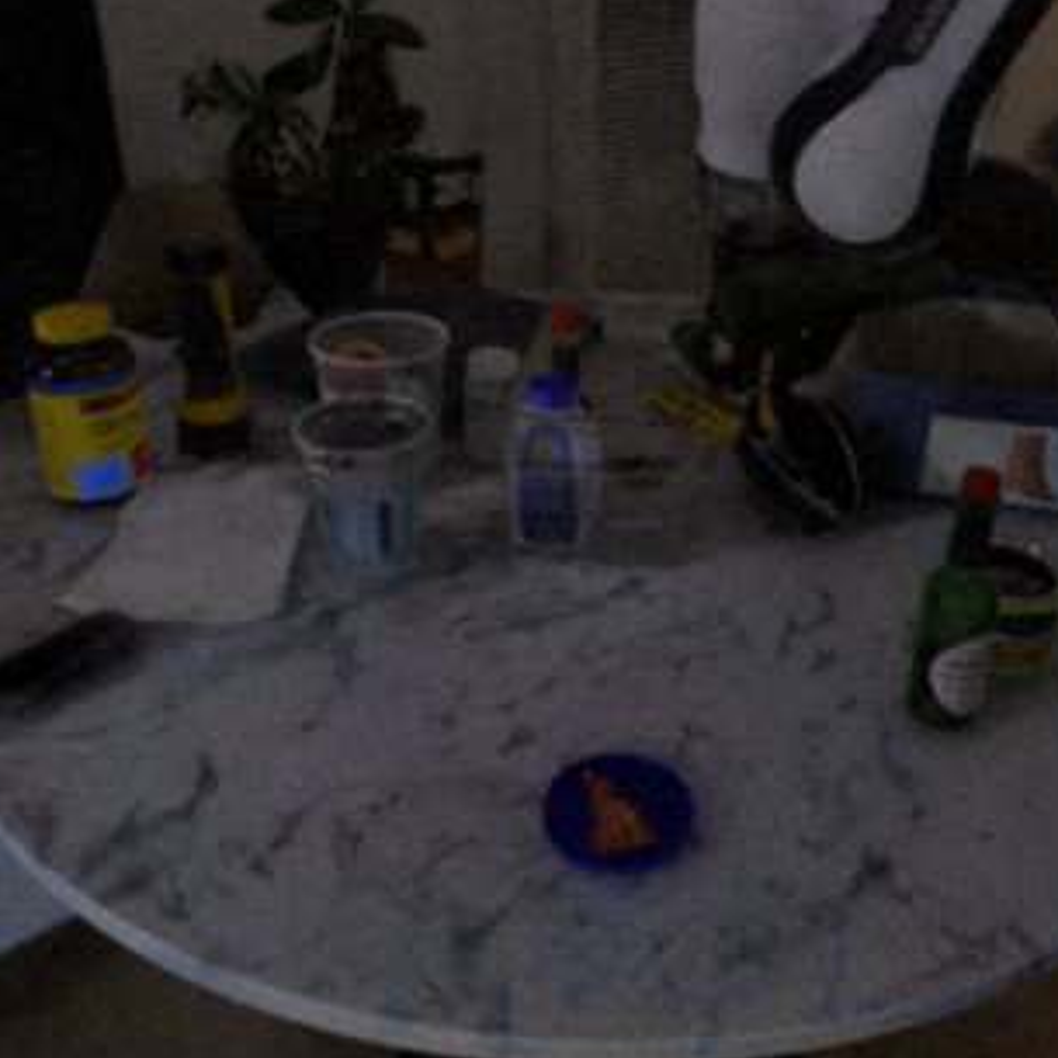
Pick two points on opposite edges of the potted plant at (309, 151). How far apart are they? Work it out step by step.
Actual size: about 25.4 cm
Edges: (232, 186), (416, 104)
Size in pixels = sqrt((416 - 232)^2 + (186 - 104)^2) = 201 px
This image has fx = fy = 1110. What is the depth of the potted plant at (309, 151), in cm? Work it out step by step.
Distance from the camera = focal length * actual size / size in pixels = 1110 * 25.4 / 201 = 140.3 cm
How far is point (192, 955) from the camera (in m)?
0.546
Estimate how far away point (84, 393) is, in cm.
87.4
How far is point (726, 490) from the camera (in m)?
0.997
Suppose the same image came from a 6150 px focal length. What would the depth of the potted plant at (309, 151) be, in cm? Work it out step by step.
Distance from the camera = focal length * actual size / size in pixels = 6150 * 25.4 / 201 = 777.2 cm
